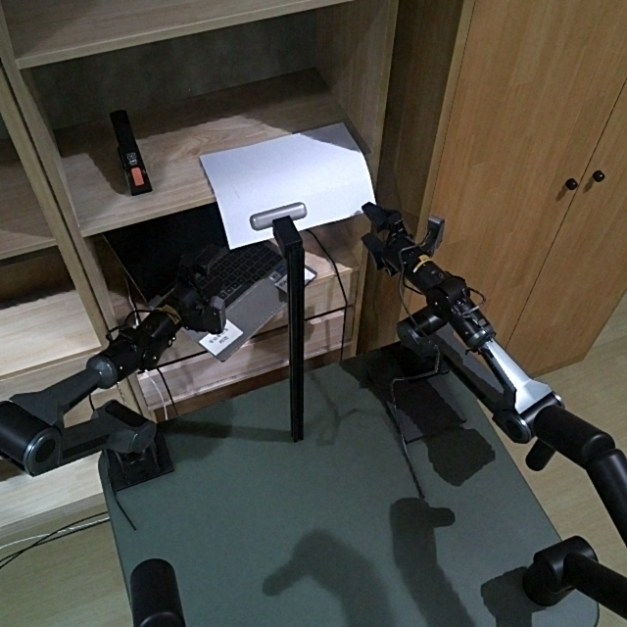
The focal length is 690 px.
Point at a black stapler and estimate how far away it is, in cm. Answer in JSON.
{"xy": [133, 164], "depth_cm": 123.7}
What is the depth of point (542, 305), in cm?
191.8
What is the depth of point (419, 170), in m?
1.322
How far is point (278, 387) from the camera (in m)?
1.435
